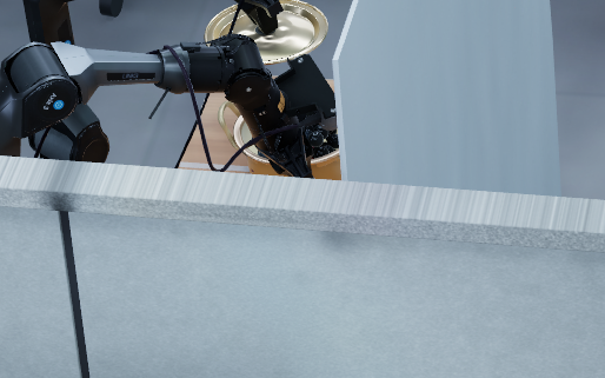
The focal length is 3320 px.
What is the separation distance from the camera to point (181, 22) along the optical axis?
6.111 metres

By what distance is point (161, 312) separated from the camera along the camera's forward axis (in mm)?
3414

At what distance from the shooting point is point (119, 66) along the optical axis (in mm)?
3947

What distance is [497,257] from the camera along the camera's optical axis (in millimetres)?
3281

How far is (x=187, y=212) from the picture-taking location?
10.888 feet

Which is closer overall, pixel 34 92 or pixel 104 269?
pixel 104 269

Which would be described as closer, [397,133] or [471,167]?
[397,133]

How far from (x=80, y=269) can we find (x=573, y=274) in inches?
20.09

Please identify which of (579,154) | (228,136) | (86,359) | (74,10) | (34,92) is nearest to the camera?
(86,359)

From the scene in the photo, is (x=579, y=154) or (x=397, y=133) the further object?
(x=579, y=154)

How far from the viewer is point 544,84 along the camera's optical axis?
4.590 metres

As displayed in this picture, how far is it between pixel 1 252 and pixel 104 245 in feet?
0.370

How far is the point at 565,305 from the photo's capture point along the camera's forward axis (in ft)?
10.824

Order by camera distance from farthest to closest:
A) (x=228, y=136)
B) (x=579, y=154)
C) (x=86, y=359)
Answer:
(x=579, y=154), (x=228, y=136), (x=86, y=359)

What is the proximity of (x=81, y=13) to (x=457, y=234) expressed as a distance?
9.744 ft

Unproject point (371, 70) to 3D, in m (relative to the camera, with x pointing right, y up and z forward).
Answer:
(0.071, 0.123, 3.428)

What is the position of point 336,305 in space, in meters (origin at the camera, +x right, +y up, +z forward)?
(0.034, -0.118, 3.360)

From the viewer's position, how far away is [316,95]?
410.7 centimetres

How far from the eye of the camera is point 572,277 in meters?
3.276

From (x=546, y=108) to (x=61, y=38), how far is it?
777mm

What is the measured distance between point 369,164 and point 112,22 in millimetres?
2728

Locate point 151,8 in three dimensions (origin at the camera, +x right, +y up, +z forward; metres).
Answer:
(-0.280, 0.334, 6.156)

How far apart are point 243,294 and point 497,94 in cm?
93.0
